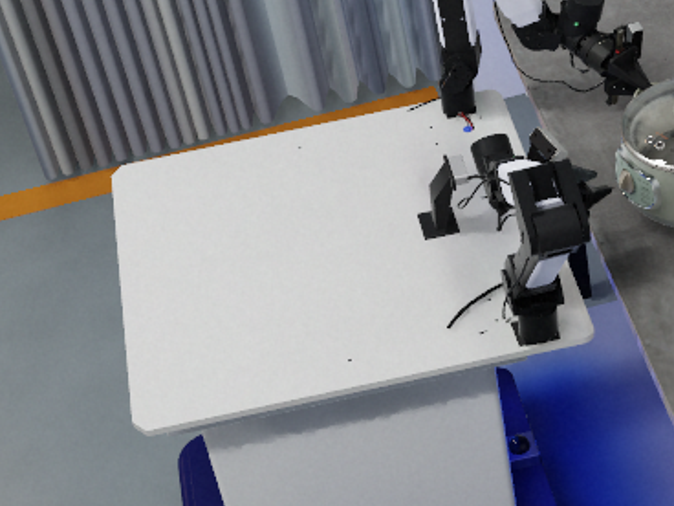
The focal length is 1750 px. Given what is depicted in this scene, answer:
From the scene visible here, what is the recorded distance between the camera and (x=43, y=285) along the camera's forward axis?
4178 mm

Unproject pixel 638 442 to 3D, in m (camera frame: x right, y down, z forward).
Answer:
(0.597, 0.376, 3.475)

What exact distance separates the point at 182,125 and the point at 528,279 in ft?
6.600

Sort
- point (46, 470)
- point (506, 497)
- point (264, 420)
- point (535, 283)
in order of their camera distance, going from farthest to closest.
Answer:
1. point (46, 470)
2. point (506, 497)
3. point (264, 420)
4. point (535, 283)

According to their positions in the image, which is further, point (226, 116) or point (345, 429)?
point (226, 116)

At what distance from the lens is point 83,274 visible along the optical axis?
418.1cm

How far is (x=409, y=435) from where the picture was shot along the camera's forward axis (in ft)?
9.567

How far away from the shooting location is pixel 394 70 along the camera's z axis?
14.622 feet

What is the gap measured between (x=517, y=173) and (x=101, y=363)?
179.1cm

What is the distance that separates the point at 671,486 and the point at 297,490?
82.6 centimetres

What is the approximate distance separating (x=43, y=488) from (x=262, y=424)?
3.269 ft

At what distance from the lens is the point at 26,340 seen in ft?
13.261

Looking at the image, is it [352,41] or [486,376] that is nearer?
[486,376]

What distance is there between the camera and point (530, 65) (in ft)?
10.499

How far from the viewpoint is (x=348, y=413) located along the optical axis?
2.861 meters

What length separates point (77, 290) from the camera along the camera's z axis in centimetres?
414.0

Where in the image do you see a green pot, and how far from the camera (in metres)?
[645,187], 2.744 metres

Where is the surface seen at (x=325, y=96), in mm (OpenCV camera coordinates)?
(-30, -399, 4453)
